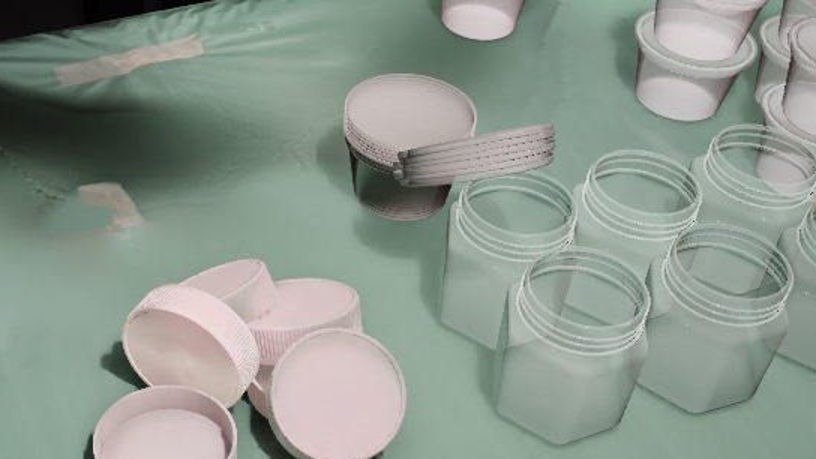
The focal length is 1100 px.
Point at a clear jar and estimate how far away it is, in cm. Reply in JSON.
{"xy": [698, 351], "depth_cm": 47.3}
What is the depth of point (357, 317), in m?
0.490
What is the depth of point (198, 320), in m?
0.441
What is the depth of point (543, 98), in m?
0.685
